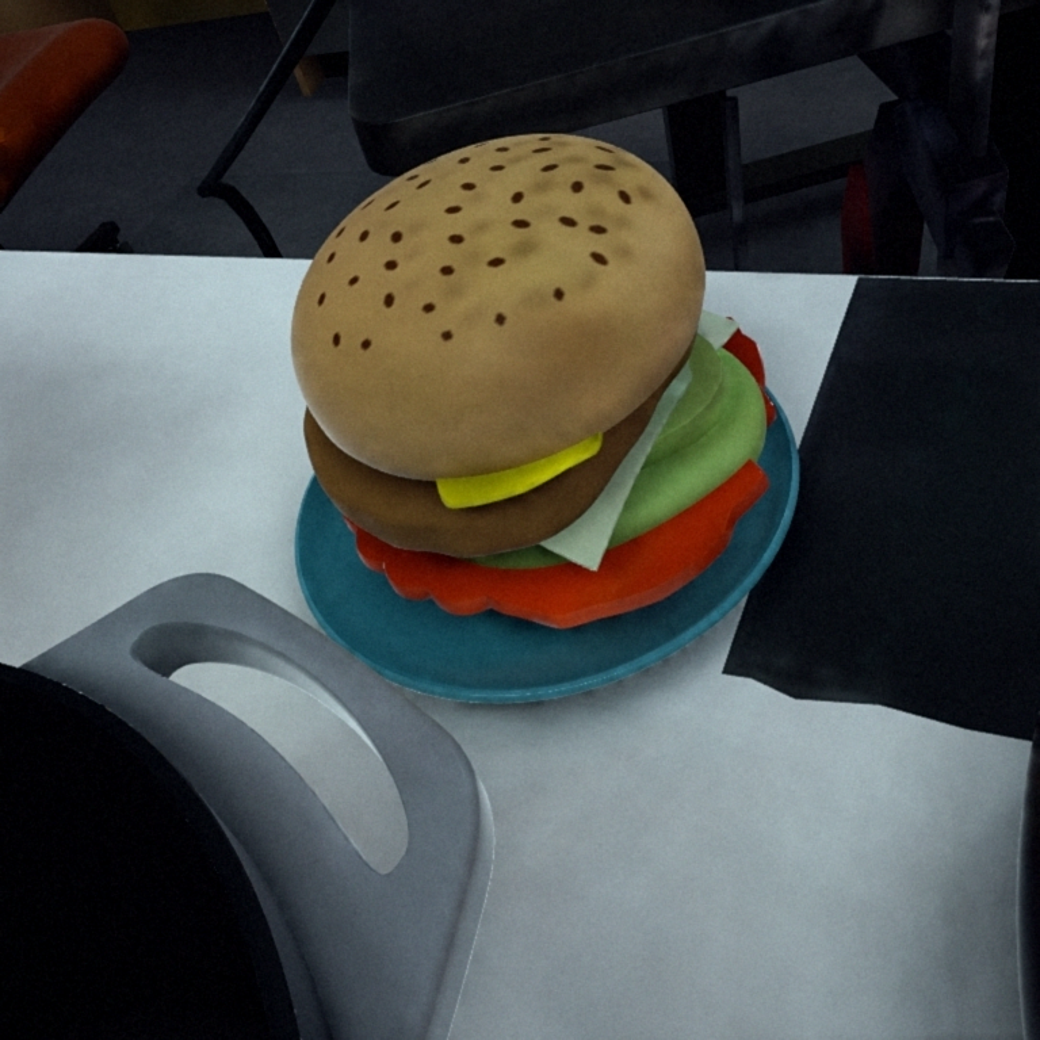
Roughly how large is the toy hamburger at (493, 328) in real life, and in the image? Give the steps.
Real span ≈ 7.4 cm
Edges: (411, 170), (639, 607)
Apparent span = sqrt((639 - 411)^2 + (607 - 170)^2) = 493 px
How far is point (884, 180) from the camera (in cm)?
40.7
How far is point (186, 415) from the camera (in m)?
0.254
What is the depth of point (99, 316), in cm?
29.6
